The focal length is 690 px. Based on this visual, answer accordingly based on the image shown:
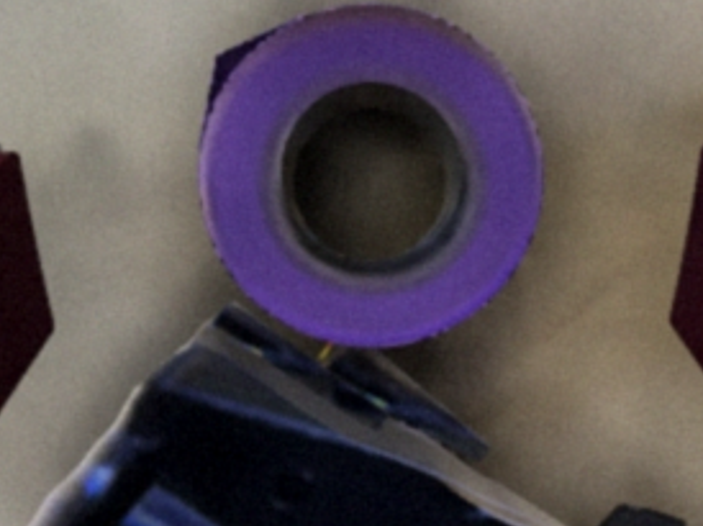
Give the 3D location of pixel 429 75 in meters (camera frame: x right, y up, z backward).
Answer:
(0.010, 0.024, -0.085)

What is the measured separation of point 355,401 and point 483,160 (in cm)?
3.7

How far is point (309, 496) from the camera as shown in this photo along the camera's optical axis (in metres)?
0.084

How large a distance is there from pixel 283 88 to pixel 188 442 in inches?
1.80

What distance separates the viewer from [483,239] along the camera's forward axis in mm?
85

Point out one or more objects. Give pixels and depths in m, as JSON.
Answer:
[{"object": "purple tape roll", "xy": [306, 60], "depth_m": 0.085}]

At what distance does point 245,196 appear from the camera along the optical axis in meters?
0.085

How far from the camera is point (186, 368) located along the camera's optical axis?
0.270 feet

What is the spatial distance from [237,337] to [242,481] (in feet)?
0.069

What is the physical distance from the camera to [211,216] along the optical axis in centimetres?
8.6

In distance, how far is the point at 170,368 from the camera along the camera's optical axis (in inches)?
3.25

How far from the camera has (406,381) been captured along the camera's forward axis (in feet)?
0.325

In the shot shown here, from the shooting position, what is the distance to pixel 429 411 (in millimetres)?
98

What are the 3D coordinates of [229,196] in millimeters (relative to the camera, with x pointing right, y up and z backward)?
(-15, 8, -85)
